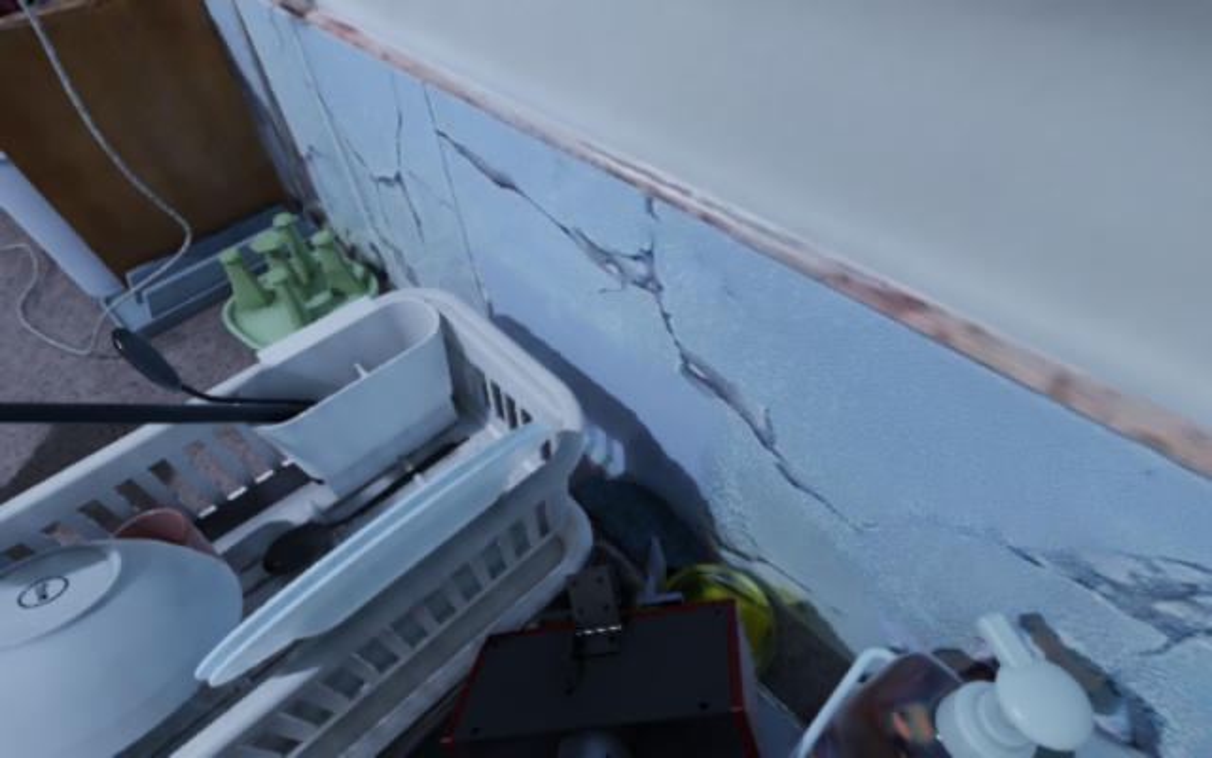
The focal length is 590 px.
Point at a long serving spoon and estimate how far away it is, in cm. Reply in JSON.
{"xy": [275, 414], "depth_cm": 39.7}
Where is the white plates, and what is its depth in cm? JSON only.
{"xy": [493, 463], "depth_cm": 28.3}
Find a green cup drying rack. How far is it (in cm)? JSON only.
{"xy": [283, 313], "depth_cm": 68.9}
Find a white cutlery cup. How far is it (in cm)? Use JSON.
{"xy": [406, 398], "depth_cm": 45.6}
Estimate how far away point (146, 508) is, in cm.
54.0
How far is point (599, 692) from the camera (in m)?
0.30
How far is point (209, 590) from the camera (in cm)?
32.9
